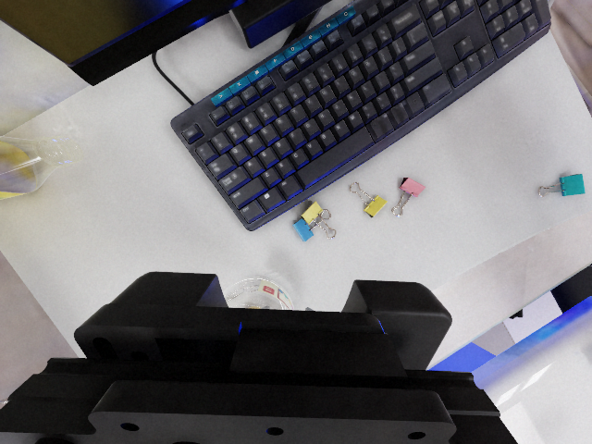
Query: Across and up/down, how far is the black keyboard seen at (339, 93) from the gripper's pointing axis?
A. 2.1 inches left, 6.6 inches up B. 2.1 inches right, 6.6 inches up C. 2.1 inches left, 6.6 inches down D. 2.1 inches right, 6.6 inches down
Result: B. 2.1 inches right, 6.6 inches up
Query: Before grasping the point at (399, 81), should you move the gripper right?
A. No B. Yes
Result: B. Yes
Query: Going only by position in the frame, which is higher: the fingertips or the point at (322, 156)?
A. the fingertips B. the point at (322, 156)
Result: B. the point at (322, 156)
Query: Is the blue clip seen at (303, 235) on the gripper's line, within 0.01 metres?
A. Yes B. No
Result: B. No
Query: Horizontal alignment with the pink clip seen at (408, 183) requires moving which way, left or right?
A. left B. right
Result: B. right
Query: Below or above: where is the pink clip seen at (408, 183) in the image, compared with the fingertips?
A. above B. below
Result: A. above
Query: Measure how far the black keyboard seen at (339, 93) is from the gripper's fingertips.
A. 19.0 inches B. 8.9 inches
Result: B. 8.9 inches
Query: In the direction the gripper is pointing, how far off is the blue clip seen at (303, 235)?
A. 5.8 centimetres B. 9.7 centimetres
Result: B. 9.7 centimetres
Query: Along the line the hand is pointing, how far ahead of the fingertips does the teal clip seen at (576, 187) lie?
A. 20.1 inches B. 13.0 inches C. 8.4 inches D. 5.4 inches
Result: D. 5.4 inches
